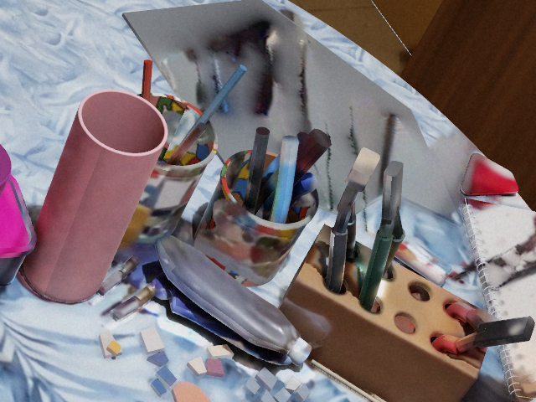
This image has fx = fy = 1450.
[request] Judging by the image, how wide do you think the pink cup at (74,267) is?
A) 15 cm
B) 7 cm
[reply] B
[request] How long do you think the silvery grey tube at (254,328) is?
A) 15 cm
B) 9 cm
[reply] A
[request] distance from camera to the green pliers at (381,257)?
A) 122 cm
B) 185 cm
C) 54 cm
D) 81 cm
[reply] A
